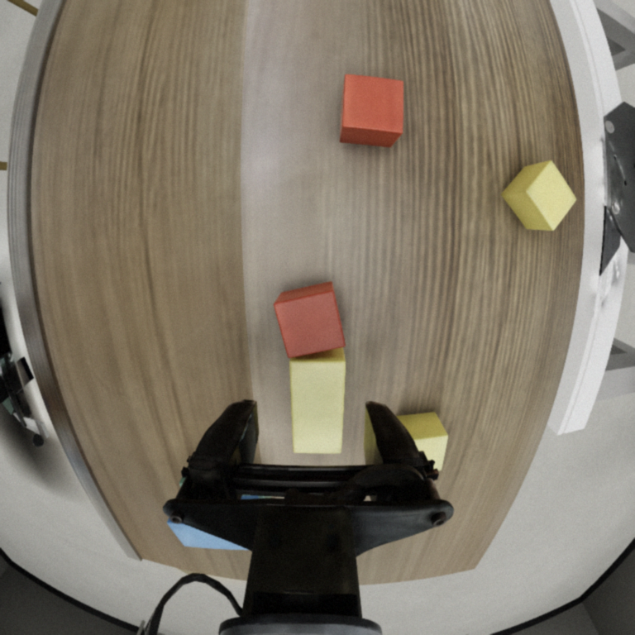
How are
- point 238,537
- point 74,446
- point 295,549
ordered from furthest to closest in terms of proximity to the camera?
point 74,446, point 238,537, point 295,549

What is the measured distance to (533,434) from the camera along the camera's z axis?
0.202m

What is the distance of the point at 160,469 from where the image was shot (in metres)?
0.216

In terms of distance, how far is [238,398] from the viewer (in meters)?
0.194

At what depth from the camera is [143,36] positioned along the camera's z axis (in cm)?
12.8

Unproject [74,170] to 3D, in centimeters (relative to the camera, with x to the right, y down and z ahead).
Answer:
(-16.5, -10.0, 15.4)

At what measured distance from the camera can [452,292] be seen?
0.173 m

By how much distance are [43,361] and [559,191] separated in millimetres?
377

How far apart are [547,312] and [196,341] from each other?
0.232 m

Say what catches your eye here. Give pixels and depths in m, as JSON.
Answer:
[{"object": "yellow rectangular block", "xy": [307, 389], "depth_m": 0.160}, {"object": "red cube", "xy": [317, 317], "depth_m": 0.149}, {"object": "yellow cube", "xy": [531, 198], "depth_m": 0.130}]

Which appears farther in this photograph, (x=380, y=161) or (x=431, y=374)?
(x=431, y=374)

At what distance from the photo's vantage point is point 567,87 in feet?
0.424

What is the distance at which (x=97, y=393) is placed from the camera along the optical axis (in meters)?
0.198

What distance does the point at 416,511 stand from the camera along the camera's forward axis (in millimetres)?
88

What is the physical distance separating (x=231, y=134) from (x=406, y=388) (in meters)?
0.184

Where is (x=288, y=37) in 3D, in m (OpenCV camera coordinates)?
(-0.017, -0.164, 0.133)

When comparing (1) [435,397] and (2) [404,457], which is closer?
(2) [404,457]

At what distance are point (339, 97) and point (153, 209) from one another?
0.410 feet
